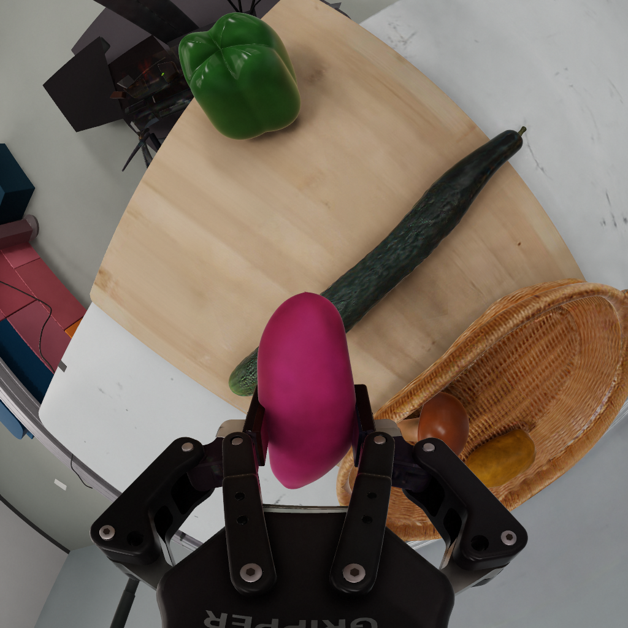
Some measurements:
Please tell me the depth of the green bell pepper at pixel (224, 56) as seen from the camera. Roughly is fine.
The camera is 13 cm from the green bell pepper at pixel (224, 56).

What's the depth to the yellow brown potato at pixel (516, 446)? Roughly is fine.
Its depth is about 28 cm.

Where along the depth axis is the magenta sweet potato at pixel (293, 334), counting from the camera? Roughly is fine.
Close to 12 cm.

